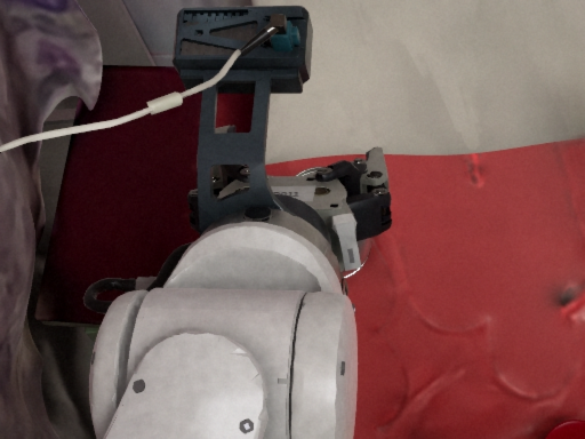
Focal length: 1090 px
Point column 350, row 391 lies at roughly 42.5 centimeters from the camera.
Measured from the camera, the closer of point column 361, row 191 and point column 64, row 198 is point column 361, row 191.
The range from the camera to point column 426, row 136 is 92.5 centimeters.
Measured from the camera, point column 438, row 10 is 96.6 centimeters away.
